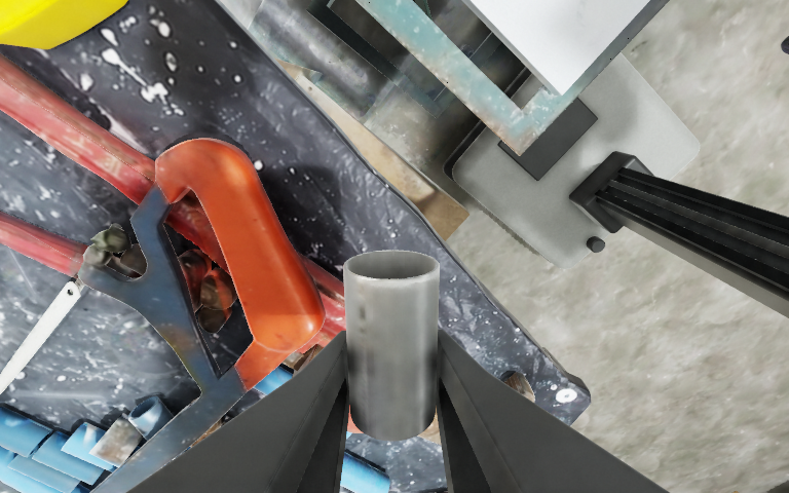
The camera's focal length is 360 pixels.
1. Distance from the end of the fingers to the large red pipe wrench at <58, 115>, please.
a) 30.9 cm b) 20.5 cm
b
2. Looking at the gripper, is the white saw blade off to its left or its right?
a) right b) left
b
3. Checking: how far is the white saw blade from my camera right now?
a) 22.9 cm b) 46.1 cm c) 93.2 cm d) 11.3 cm
a
4. In the image from the wrist camera, what shift lines the gripper up on the orange handled hacksaw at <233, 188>?
a) left 7.7 cm and up 3.0 cm b) right 7.7 cm and down 3.0 cm c) left 7.7 cm and down 3.0 cm d) right 7.7 cm and up 3.0 cm
a
5. Would a 17 cm advance of the TCP along its approach vector fall short of the orange handled hacksaw?
a) No b) Yes
a
